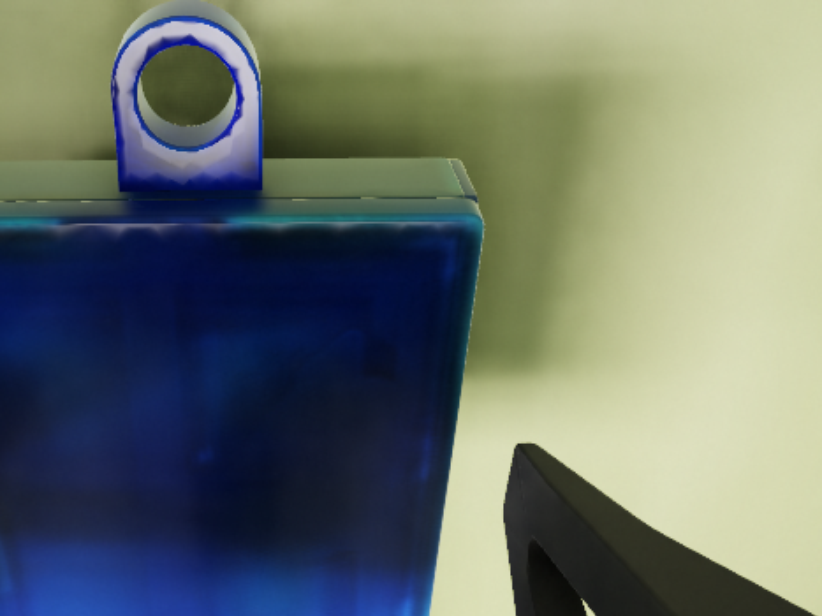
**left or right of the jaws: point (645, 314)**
Right

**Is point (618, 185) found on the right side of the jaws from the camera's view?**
Yep

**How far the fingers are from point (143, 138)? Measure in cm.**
5.1 cm

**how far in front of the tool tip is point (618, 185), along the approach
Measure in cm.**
4.1 cm

